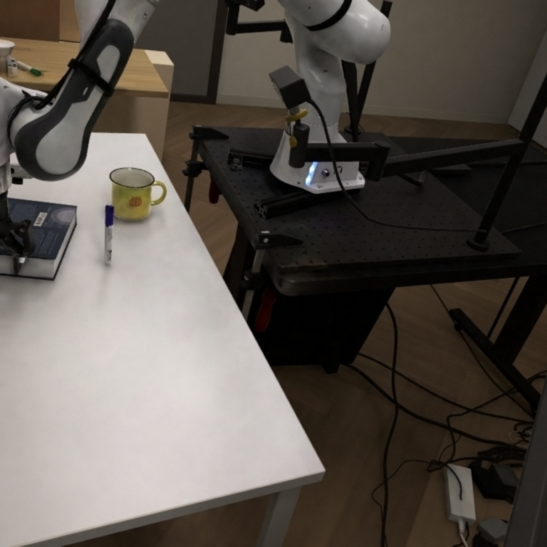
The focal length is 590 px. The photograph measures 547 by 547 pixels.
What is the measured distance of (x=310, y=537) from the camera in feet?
5.077

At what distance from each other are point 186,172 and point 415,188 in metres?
0.593

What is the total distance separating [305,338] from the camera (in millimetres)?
1842

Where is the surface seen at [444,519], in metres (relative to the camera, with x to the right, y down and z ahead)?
(0.486, 0.699, 1.667)

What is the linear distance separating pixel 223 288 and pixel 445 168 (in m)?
0.813

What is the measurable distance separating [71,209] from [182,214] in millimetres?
258

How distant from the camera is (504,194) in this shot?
1.225 m

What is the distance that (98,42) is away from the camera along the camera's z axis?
0.834 meters

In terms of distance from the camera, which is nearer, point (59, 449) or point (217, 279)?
point (59, 449)

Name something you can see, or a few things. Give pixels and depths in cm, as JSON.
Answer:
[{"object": "white marker", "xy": [109, 253], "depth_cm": 113.3}, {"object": "yellow mug", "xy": [131, 196], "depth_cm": 126.8}, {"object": "white rectangular block", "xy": [456, 508], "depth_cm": 166.2}]

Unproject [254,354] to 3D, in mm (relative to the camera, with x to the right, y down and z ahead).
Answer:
(-33, 141, 1022)

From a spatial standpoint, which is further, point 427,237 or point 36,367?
point 427,237

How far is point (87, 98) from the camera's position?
0.855 meters

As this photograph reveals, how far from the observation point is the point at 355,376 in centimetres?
208.9

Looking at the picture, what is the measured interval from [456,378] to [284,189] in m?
1.203

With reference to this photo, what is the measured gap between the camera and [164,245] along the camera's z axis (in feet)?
4.102

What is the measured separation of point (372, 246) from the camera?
1.220 m
